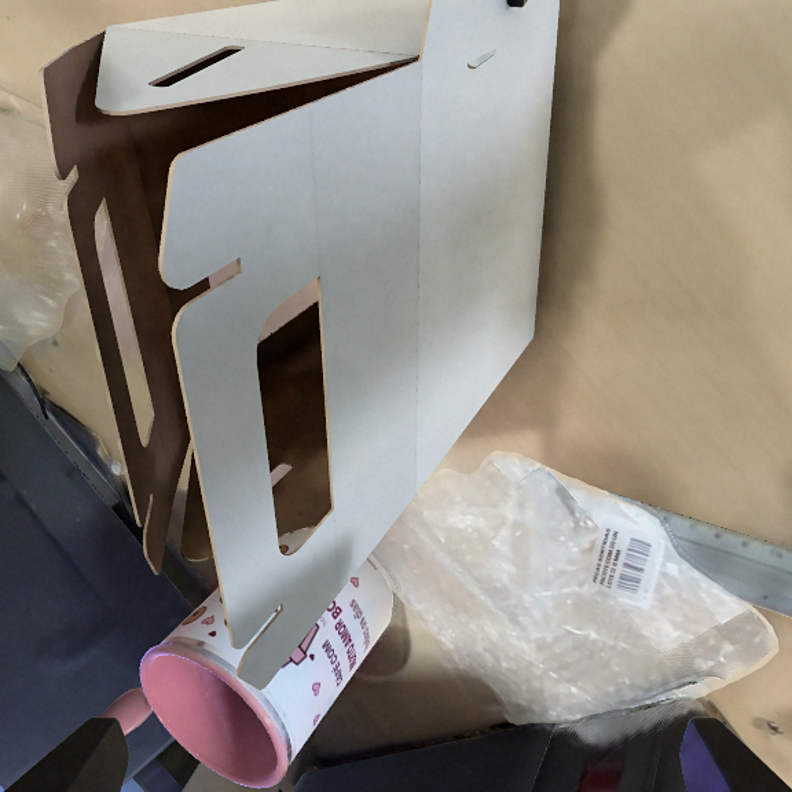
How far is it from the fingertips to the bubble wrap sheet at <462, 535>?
About 226 mm.
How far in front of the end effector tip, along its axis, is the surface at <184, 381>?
About 20 mm.
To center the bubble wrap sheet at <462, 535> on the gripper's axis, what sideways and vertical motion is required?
Right: 19 mm, down: 129 mm.
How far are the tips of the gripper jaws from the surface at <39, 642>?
About 392 mm.
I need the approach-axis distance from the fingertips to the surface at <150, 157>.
About 132 mm.
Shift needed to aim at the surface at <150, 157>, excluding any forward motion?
Left: 72 mm, up: 56 mm.
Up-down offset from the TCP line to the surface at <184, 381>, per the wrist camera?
Up: 50 mm.
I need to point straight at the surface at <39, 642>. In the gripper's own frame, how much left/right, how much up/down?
Left: 225 mm, down: 239 mm.
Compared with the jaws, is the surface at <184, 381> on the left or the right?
Left.
